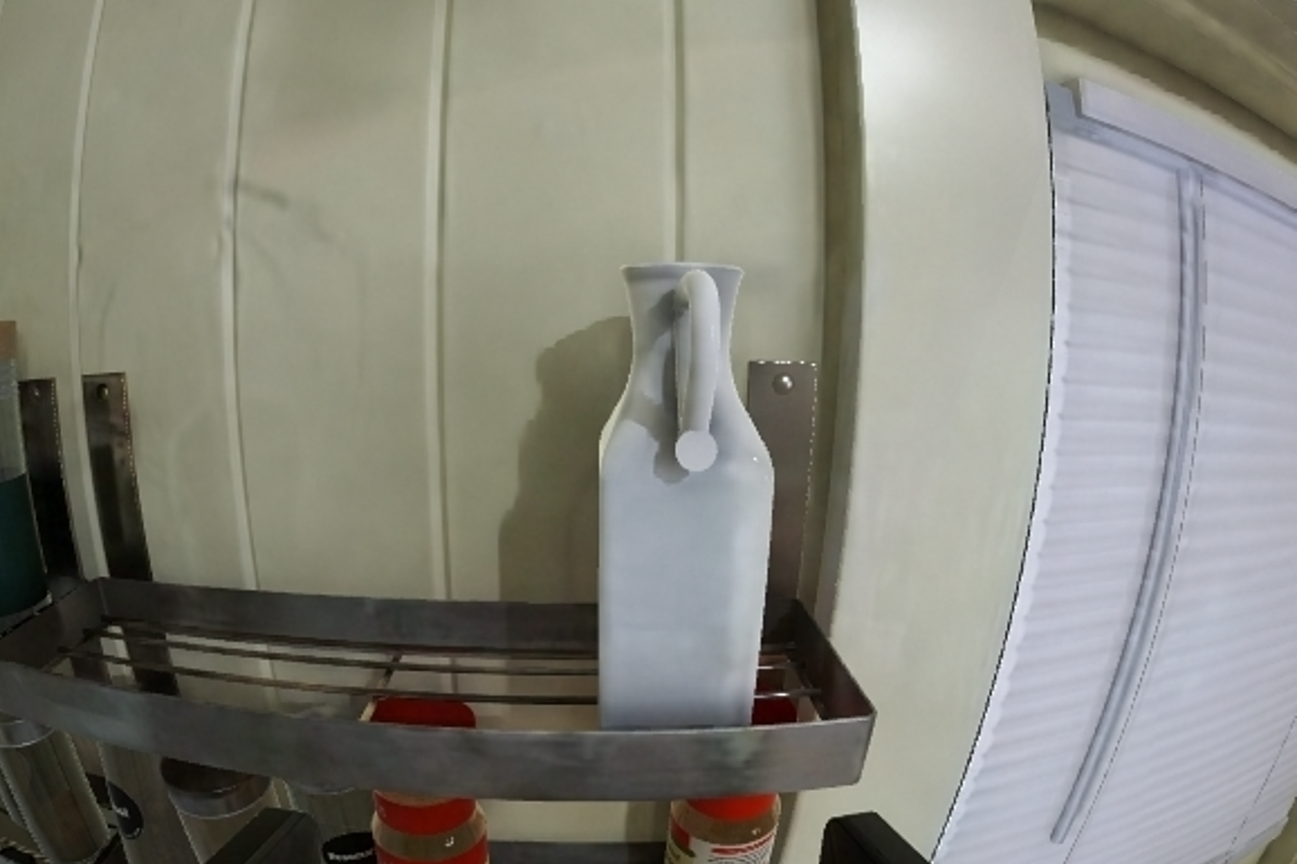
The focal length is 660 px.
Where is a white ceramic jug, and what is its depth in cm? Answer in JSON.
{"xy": [663, 629], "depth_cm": 17.3}
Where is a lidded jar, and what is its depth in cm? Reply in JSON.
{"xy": [5, 582], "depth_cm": 20.6}
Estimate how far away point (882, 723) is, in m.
0.240
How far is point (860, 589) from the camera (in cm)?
22.7
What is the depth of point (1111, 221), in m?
0.293
